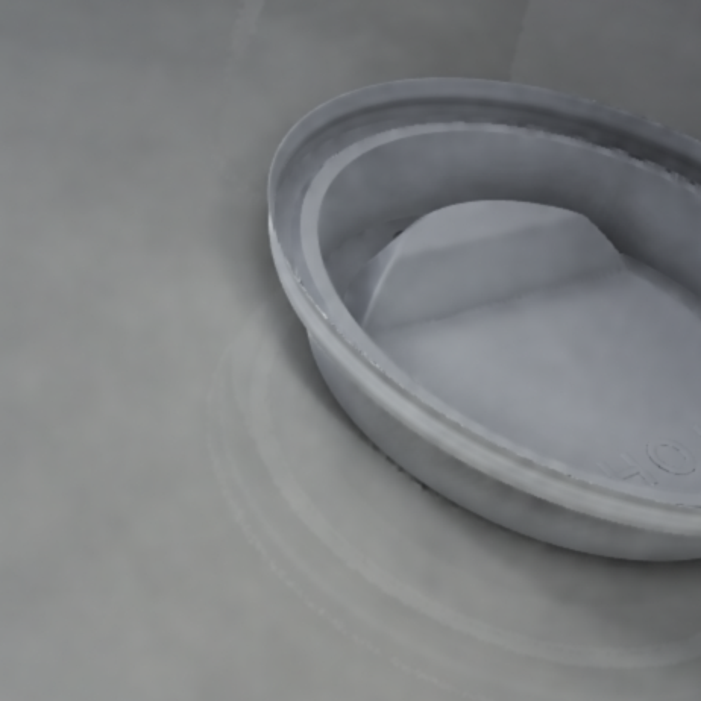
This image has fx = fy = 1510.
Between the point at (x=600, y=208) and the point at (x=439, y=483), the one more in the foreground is the point at (x=439, y=483).
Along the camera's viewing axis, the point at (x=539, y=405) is 20cm out.
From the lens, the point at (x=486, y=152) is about 23cm away.
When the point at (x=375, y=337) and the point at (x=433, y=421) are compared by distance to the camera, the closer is the point at (x=433, y=421).
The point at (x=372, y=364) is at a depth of 17cm.
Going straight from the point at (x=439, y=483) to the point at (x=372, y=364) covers 2cm.
